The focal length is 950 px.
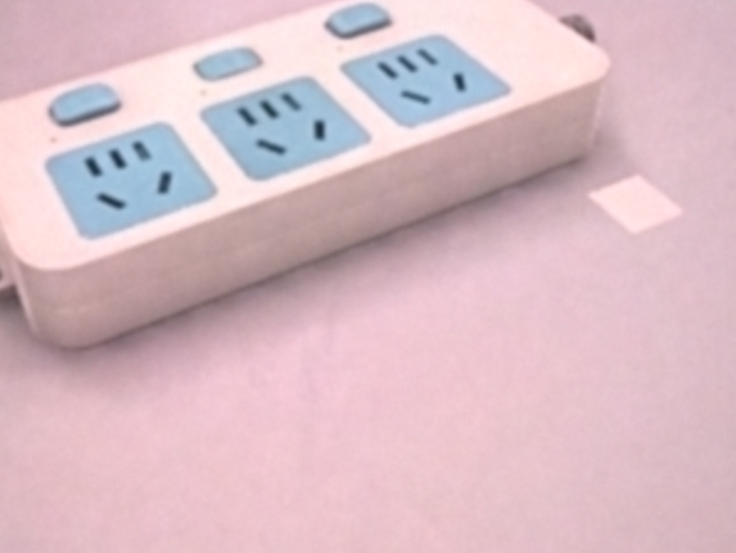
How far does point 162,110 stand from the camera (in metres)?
0.24

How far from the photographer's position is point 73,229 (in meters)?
0.21

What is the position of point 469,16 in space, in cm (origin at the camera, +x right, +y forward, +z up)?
(2.9, 27.4, 7.5)

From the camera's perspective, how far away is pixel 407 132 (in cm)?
23.5

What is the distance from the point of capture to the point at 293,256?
23.6 centimetres

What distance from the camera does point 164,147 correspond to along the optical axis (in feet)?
0.74

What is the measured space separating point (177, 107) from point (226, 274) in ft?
0.15

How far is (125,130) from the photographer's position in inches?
9.12

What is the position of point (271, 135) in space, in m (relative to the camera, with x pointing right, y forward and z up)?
(-0.024, 0.232, 0.035)

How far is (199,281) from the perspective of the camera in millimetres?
223

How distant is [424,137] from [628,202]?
0.159 feet

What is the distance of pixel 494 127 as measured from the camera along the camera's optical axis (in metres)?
0.24

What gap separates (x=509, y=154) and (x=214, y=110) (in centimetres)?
7.8

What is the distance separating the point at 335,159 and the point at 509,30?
0.247 feet
